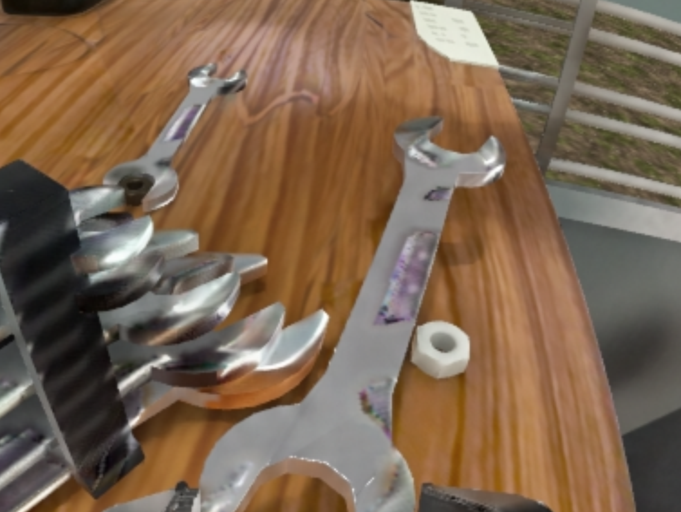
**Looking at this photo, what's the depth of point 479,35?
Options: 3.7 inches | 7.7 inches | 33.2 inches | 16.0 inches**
16.0 inches

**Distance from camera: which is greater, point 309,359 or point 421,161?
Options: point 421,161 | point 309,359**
point 421,161

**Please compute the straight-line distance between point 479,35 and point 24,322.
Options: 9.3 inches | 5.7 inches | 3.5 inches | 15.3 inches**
15.3 inches

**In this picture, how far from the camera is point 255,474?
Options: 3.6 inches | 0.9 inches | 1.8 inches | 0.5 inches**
3.6 inches

